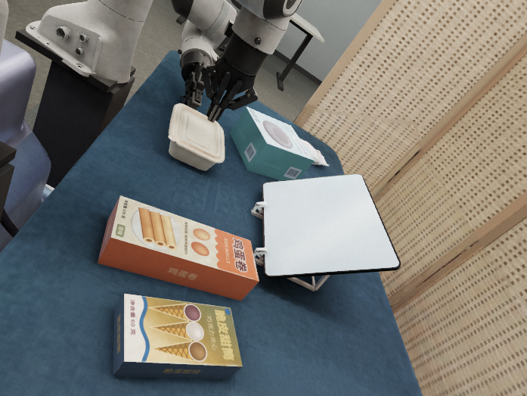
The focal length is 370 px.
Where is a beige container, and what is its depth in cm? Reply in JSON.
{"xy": [187, 157], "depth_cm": 76.4}
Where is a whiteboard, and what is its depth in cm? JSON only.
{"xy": [338, 212], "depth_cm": 72.3}
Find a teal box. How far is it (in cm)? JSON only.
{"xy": [275, 150], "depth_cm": 89.3}
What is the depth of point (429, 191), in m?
1.37
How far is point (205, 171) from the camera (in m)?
0.80
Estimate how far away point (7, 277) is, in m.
0.41
